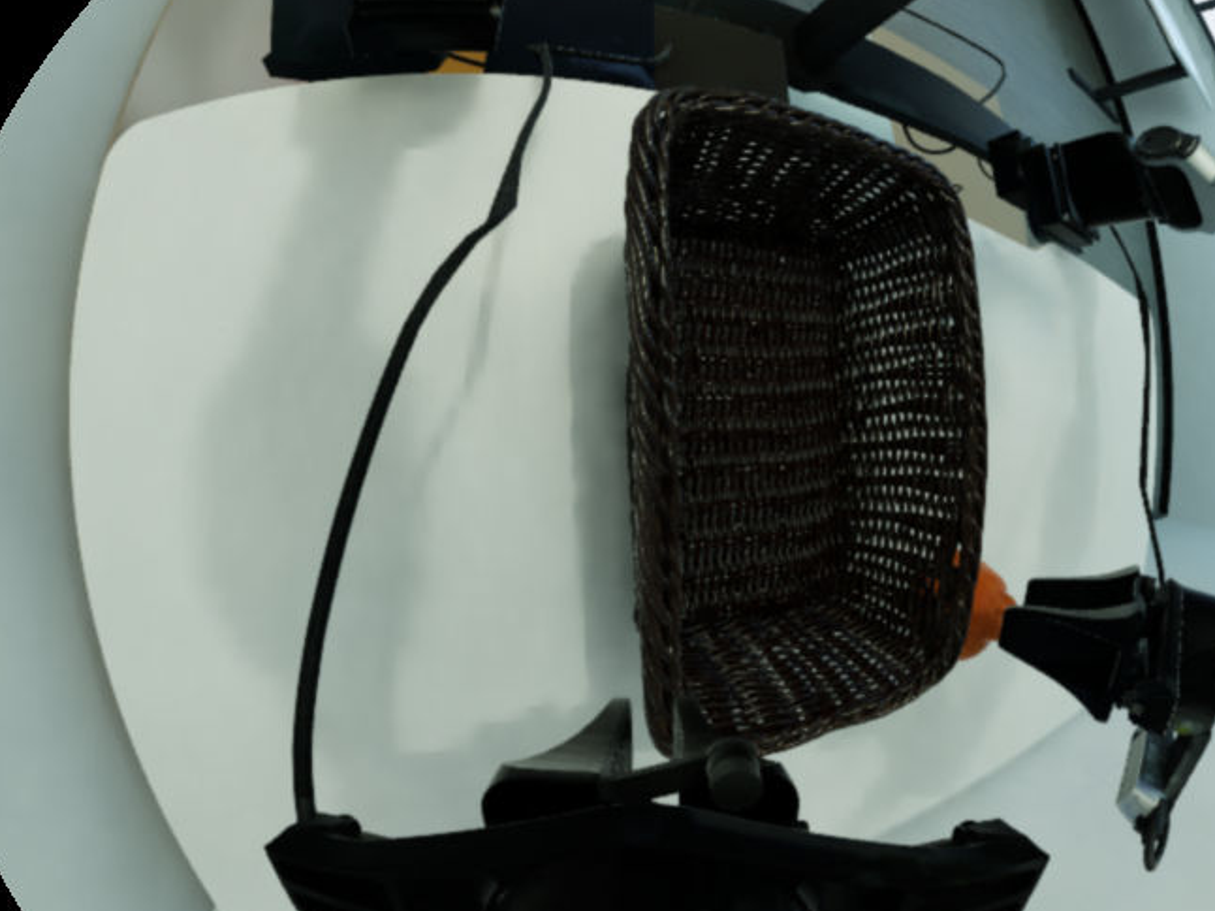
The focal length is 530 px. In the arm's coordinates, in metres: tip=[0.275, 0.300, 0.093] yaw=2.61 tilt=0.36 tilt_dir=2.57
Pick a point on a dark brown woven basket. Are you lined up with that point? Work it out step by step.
Dark brown woven basket: pixel (651, 364)
Spot straight below the gripper: (577, 601)
Offset right in the picture ≈ 0.012 m
Offset up in the picture ≈ 0.117 m
Picture right, in the arm's axes = (cos(yaw), sin(yaw)) = (cos(2.61), sin(2.61)) = (-0.862, 0.507)
Picture up, in the arm's axes = (-sin(yaw), cos(yaw)) = (-0.507, -0.862)
Move = offset right × picture right + offset up × picture up = 0.012 × (-0.862, 0.507) + 0.117 × (-0.507, -0.862) = (-0.070, -0.095) m
New position = tip + move = (0.275, 0.300) + (-0.070, -0.095) = (0.205, 0.205) m
Distance to move = √((-0.070)² + (-0.095)²) = 0.118 m
Lined up (within 0.02 m)? 0.118 ≥ 0.02, so no
